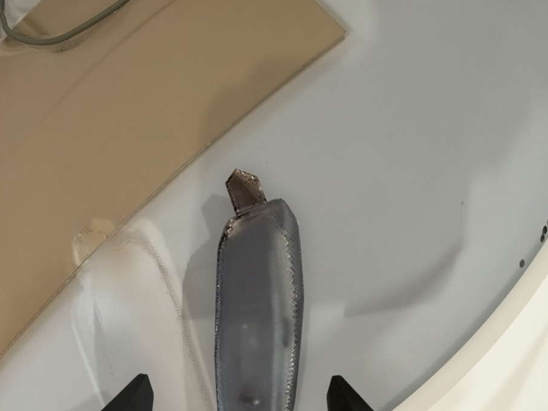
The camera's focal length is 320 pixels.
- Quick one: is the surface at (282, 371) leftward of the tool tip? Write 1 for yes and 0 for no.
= 0
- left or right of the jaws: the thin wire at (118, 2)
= left
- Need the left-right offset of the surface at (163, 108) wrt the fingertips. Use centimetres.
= 3.1 to the left
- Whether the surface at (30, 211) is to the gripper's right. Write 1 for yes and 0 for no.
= 0
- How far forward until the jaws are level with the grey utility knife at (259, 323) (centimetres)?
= 1.7
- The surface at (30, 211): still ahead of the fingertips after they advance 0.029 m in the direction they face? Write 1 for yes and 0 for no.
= 1
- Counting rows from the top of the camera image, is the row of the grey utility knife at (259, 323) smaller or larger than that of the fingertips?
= smaller
